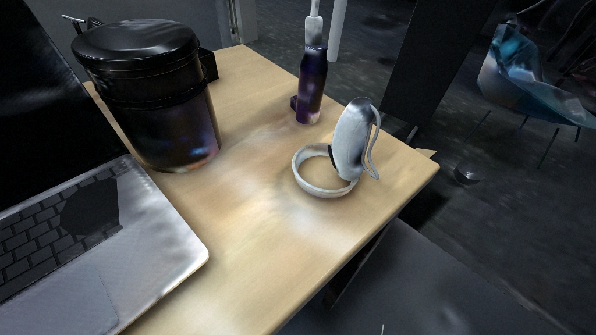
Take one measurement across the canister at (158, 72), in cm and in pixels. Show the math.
True size: about 12.4 cm
Endpoints: (107, 106), (198, 47)
Size in the image = sqrt((198 - 107)^2 + (106 - 47)^2) = 108 px
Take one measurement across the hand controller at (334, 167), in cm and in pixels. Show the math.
True size: about 12.6 cm
Endpoints: (308, 192), (380, 125)
Size in the image = sqrt((380 - 308)^2 + (192 - 125)^2) = 98 px
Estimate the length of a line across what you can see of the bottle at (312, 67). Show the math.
True size: about 16.8 cm
Endpoints: (306, 124), (319, 16)
Size in the image = sqrt((319 - 306)^2 + (124 - 16)^2) = 109 px
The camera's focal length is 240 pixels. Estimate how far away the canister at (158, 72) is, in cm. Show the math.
Depth = focal length * true size / size in the image = 240 * 12.4 / 108 = 27.6 cm
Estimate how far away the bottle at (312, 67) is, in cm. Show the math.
Depth = focal length * true size / size in the image = 240 * 16.8 / 109 = 37.0 cm
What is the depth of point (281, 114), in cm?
45.7
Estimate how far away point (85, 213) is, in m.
0.276
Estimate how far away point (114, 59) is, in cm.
22.6
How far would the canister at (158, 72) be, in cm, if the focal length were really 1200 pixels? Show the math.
Depth = focal length * true size / size in the image = 1200 * 12.4 / 108 = 137.8 cm
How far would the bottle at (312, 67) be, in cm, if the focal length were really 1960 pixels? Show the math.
Depth = focal length * true size / size in the image = 1960 * 16.8 / 109 = 302.1 cm
